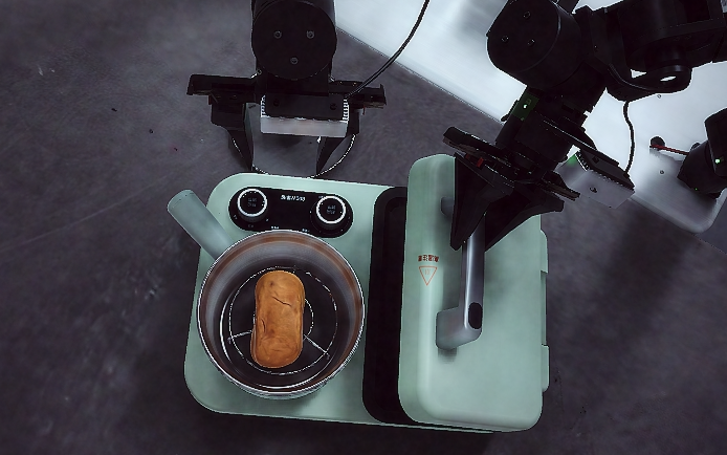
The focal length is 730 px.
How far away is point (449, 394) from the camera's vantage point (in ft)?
2.14

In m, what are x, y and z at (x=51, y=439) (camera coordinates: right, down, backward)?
(-0.328, 0.223, -0.760)

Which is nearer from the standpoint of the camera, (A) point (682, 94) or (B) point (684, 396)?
(B) point (684, 396)

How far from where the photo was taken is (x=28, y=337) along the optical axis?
78.8 centimetres

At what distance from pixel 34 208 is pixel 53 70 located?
178 millimetres

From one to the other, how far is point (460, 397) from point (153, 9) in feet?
2.03

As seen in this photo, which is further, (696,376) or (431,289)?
(696,376)

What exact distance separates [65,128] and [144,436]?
0.37 m

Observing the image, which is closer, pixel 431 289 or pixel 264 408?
pixel 431 289

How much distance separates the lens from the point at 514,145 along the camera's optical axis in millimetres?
616

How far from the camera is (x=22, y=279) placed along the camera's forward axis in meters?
0.81

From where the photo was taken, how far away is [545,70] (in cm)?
55.0

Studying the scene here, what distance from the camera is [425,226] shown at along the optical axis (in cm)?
68.3

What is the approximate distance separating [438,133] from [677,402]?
0.42 metres

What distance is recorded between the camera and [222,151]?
87.4 cm

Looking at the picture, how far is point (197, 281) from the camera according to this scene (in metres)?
0.77

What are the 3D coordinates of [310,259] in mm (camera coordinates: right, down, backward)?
(-56, 33, -761)

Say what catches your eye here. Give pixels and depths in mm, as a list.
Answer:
- orange brown food [269,336]: 681 mm
